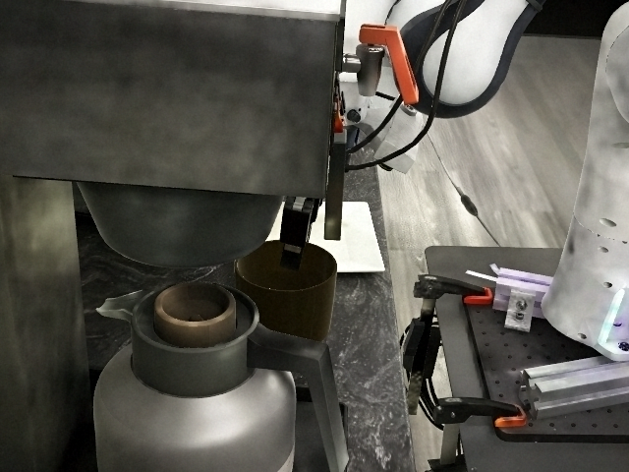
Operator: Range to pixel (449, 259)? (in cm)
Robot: 135.5 cm
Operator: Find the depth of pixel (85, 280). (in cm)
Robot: 104.7 cm
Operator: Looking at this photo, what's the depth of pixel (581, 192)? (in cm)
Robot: 101.6 cm
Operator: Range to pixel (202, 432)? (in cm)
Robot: 64.7 cm
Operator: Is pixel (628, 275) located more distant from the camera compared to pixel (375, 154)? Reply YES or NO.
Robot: YES
